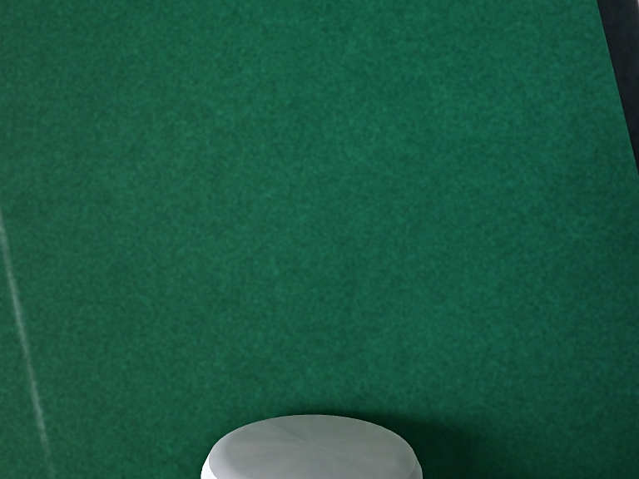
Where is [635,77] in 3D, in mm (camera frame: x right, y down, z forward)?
(62, -32, 92)

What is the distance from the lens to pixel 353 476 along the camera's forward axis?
6.7cm

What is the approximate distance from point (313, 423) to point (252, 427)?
0.011 m

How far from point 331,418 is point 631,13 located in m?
0.097

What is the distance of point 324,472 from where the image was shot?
2.69 inches

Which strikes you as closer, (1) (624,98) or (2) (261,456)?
(2) (261,456)

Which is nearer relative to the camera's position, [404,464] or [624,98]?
[404,464]

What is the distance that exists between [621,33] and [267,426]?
0.338 feet

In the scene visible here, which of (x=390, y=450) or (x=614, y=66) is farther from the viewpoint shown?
(x=614, y=66)

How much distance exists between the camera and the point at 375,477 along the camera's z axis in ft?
0.220

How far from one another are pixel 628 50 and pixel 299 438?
0.319 feet

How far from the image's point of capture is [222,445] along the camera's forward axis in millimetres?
78

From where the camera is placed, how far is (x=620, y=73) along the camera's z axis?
0.313 ft

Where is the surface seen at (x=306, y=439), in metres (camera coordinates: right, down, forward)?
(-0.002, 0.034, 0.080)

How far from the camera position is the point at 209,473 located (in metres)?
0.071

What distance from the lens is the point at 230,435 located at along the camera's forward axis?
83 millimetres

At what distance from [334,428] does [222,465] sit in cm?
2.2

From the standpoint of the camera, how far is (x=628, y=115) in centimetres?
9.6

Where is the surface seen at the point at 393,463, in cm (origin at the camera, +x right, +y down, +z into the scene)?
(1.1, 3.4, 7.1)

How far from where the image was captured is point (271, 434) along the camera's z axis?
0.082 meters

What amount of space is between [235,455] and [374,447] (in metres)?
0.023
